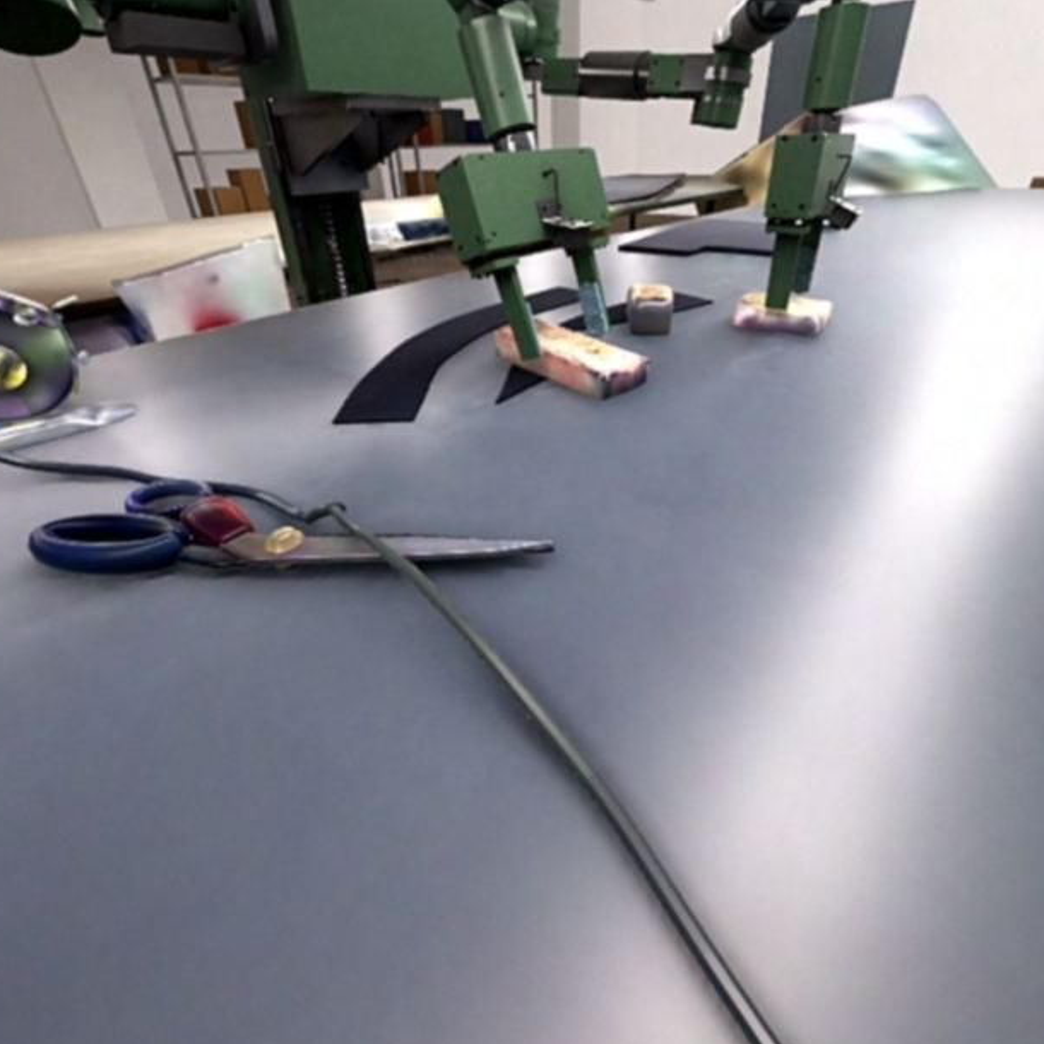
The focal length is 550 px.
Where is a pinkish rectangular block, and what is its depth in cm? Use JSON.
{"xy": [560, 361], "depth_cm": 49.2}
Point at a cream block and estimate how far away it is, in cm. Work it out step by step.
Location: (817, 312)
Opposite edges: (734, 307), (829, 321)
Apparent span = √((829 − 734)² + (321 − 307)²) = 96 px
Actual span ≈ 10.4 cm
Distance = focal length × actual span ÷ apparent span = 550 × 10.4 ÷ 96 = 59.6 cm
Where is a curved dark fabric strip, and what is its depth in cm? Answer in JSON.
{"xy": [391, 397], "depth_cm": 48.0}
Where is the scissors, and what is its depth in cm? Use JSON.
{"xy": [110, 534], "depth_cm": 30.5}
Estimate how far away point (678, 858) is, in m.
0.170
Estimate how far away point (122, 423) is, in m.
0.457
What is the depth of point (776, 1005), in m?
0.140
